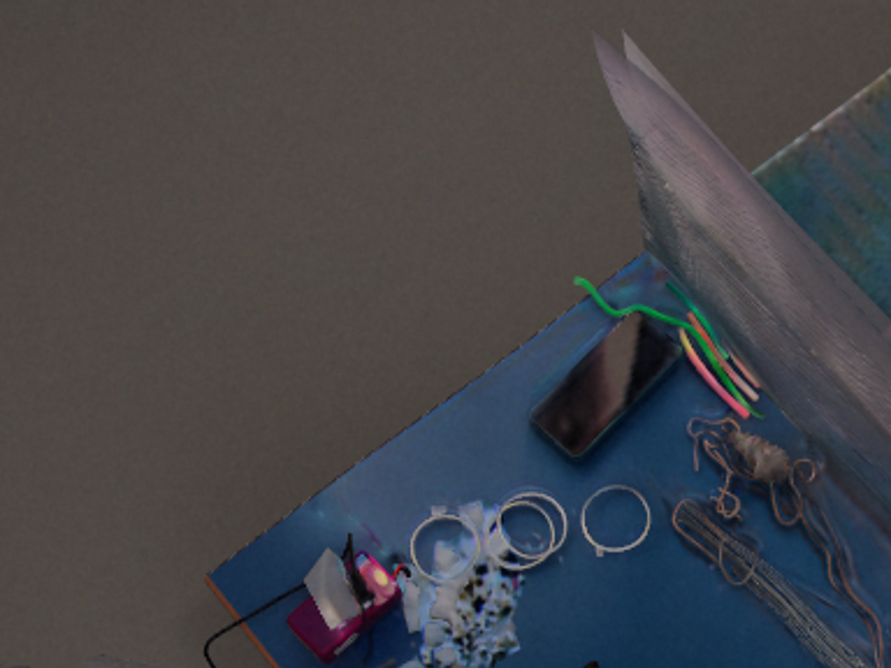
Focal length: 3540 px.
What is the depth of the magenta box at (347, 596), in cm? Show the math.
True size ≈ 8.8 cm
Endpoints: (315, 561), (373, 625)
Apparent size = √((373 − 315)² + (625 − 561)²) = 86 px
Distance from the camera = focal length × true size / apparent size = 3540 × 8.8 / 86 = 362.2 cm
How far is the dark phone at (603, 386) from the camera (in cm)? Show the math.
True size ≈ 16.8 cm
Endpoints: (550, 440), (661, 329)
Apparent size = √((661 − 550)² + (440 − 329)²) = 157 px
Distance from the camera = focal length × true size / apparent size = 3540 × 16.8 / 157 = 378.8 cm
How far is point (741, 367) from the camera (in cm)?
372.2
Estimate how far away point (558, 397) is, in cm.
371.6
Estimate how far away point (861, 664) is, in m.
3.616
